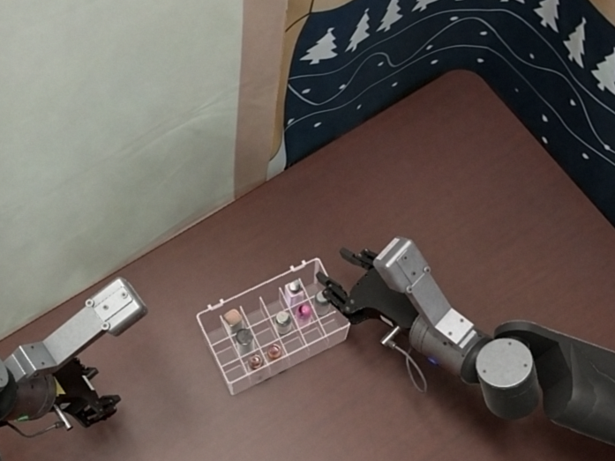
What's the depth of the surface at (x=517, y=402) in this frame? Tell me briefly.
I'd say 95.9 centimetres.
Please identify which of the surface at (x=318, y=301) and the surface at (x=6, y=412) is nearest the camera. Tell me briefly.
the surface at (x=6, y=412)
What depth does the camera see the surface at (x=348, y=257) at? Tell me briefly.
Somewhere near 113.2 centimetres.
